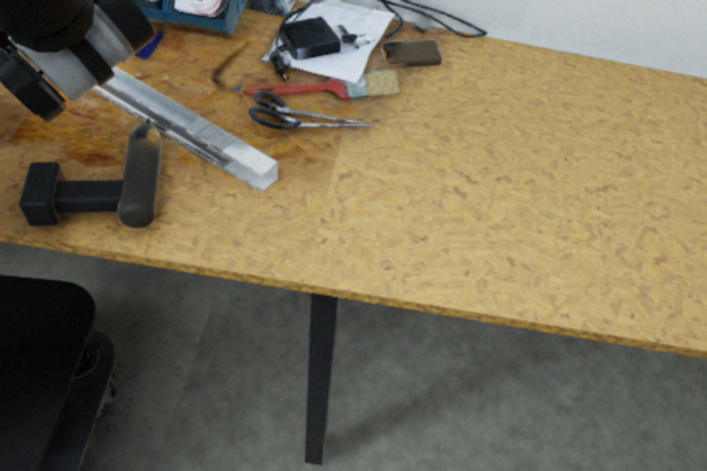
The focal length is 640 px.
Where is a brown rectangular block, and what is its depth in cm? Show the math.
Pixel: (416, 54)
Edges: (382, 55), (439, 51)
Size in pixels = √((439 - 382)² + (55 - 51)²) = 57 px
Real size ≈ 10.4 cm
Depth = focal length · real size / size in pixels = 640 · 10.4 / 57 = 116.8 cm
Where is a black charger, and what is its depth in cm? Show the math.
Pixel: (320, 39)
Edges: (284, 43), (335, 33)
Size in pixels = √((335 - 284)² + (43 - 33)²) = 52 px
Real size ≈ 8.6 cm
Depth = focal length · real size / size in pixels = 640 · 8.6 / 52 = 105.8 cm
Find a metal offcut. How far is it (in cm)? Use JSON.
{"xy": [261, 165], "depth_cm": 87.8}
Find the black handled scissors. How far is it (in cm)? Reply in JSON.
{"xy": [252, 115], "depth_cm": 94.4}
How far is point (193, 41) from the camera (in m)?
1.08
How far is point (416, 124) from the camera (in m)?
1.03
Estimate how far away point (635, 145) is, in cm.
108.0
